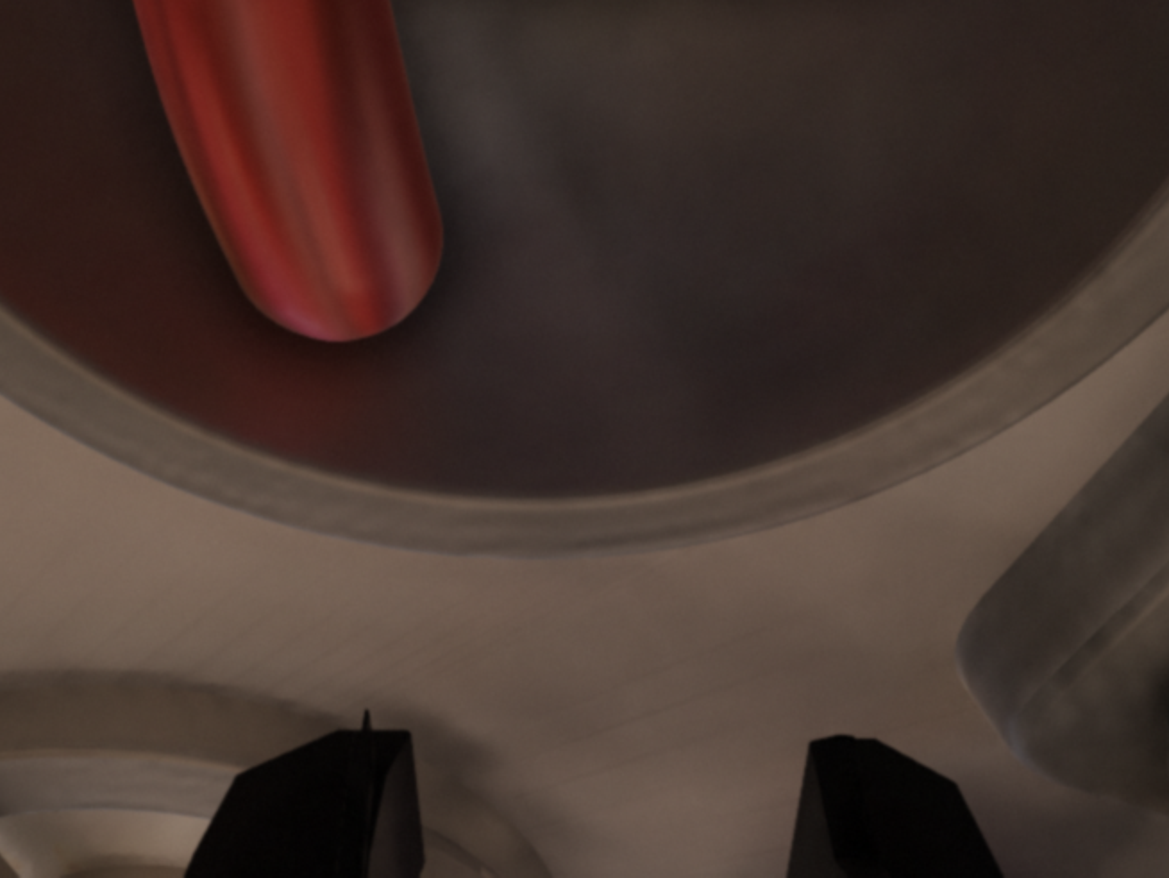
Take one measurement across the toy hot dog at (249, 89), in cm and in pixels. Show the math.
Physical size ≈ 2.6 cm
Endpoints: (163, 107), (402, 58)
Size in the image = √((402 − 163)² + (107 − 58)²) = 244 px
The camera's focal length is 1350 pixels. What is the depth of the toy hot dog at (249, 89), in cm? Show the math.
Depth = focal length × physical size / size in the image = 1350 × 2.6 / 244 = 14.4 cm
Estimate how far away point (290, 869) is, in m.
0.10
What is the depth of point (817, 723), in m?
0.19
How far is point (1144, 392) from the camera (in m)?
0.15
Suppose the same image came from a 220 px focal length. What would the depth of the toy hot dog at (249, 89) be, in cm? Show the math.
Depth = focal length × physical size / size in the image = 220 × 2.6 / 244 = 2.3 cm
